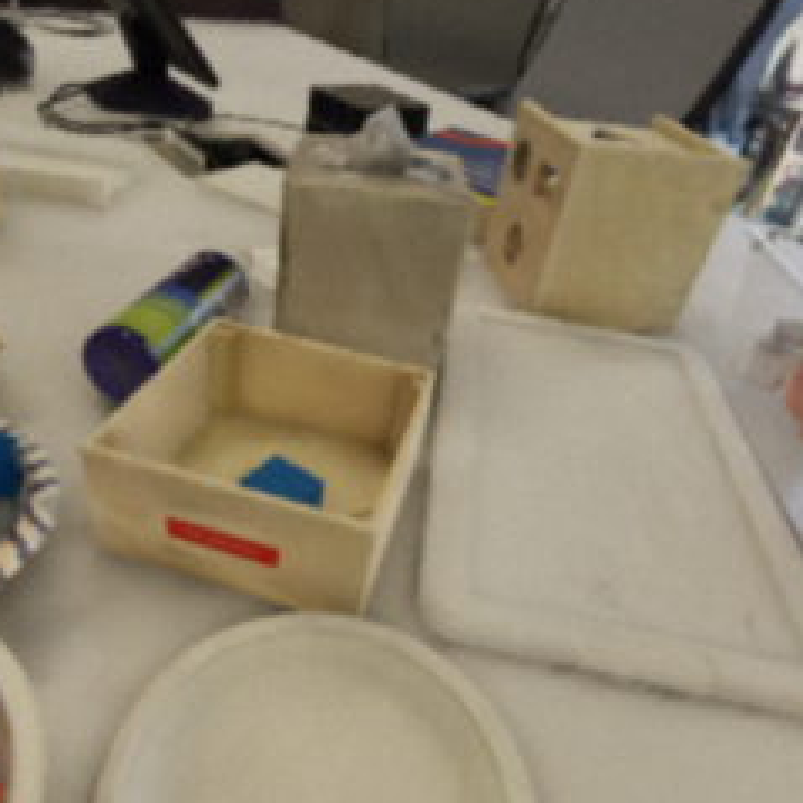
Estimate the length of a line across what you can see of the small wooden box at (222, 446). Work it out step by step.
Actual size: about 13.4 cm
Opposite edges: (114, 413), (399, 501)
Apparent size = sqrt((399 - 114)^2 + (501 - 413)^2) = 298 px
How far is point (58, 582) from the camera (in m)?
0.302
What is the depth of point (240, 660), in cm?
26.9
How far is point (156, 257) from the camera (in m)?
0.576
